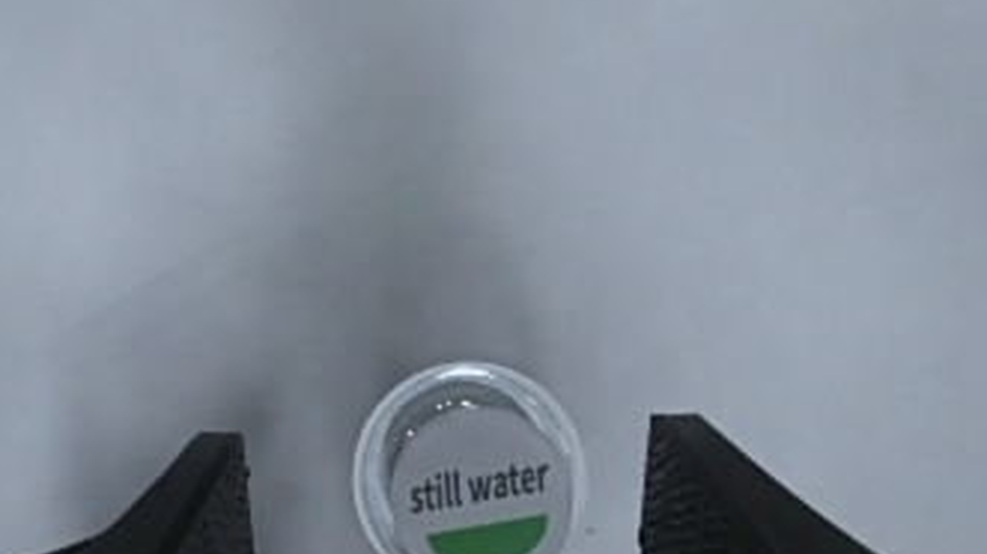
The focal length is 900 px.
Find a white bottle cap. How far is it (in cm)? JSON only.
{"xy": [487, 466], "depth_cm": 15.1}
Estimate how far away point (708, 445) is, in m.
0.11
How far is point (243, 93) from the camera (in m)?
0.35
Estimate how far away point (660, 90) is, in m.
0.34
